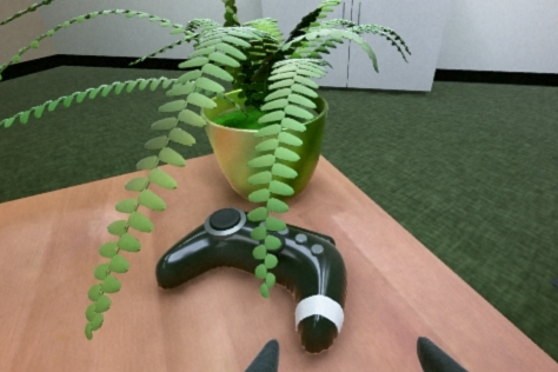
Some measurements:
Input: Report the distance the spot at pixel (409, 344) lies ahead of the fingertips along the gripper's heading.
Output: approximately 0.064 m
Input: What's the range from the camera to the spot at pixel (190, 357)?
Output: approximately 0.199 m
Input: gap between jaw tips and the spot at pixel (133, 297)?
Output: approximately 0.190 m
